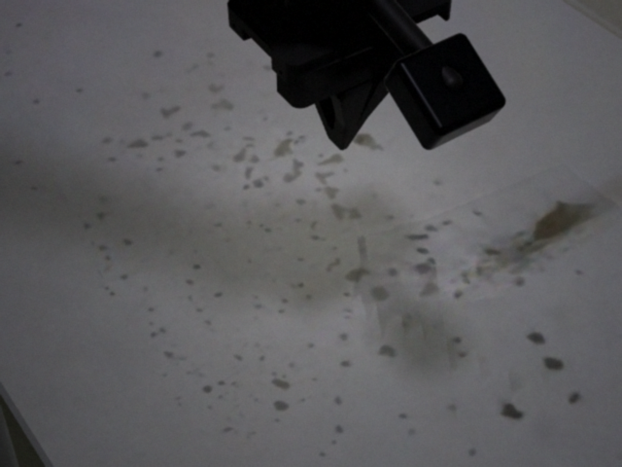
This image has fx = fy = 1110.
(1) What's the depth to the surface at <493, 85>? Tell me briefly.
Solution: 519 mm or so.
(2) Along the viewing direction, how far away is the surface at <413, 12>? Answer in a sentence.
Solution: I'd estimate 566 mm.
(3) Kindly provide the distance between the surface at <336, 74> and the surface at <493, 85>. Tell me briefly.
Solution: Best guess: 84 mm.
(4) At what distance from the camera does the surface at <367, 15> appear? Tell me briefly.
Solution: Somewhere near 550 mm.
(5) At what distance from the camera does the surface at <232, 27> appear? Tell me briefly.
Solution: Maybe 577 mm.
